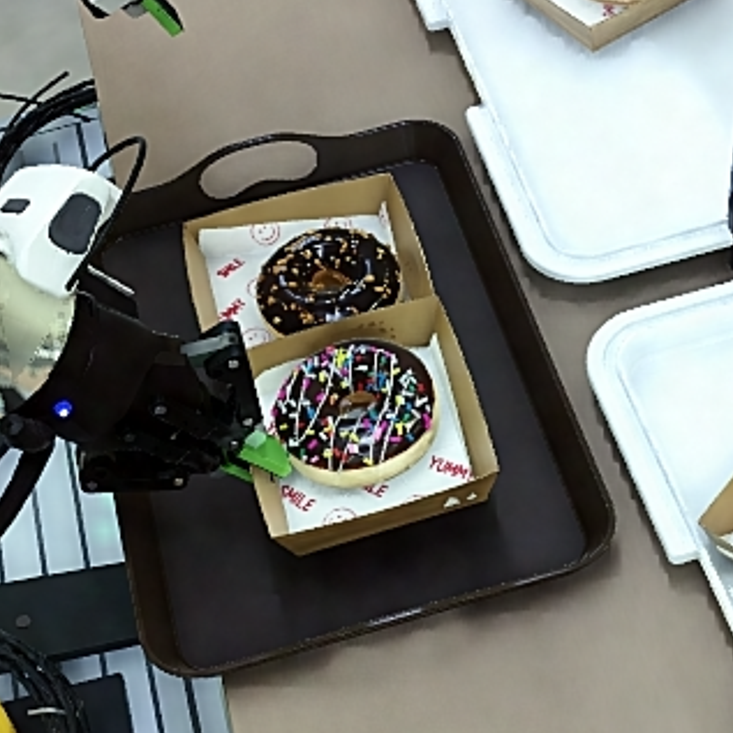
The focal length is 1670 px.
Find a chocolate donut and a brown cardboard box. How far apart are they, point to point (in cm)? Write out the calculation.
Chocolate donut: at (297, 408), depth ≈ 94.7 cm
Brown cardboard box: at (419, 324), depth ≈ 99.7 cm
Gap across the image ≈ 8.6 cm
Depth gap = 99.7 − 94.7 = 5.0 cm
Distance = √(gap across the image² + depth gap²) = √(8.6² + 5.0²) = 9.9 cm
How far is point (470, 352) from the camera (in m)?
1.051
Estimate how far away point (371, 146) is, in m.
1.156
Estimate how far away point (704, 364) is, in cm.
102.3
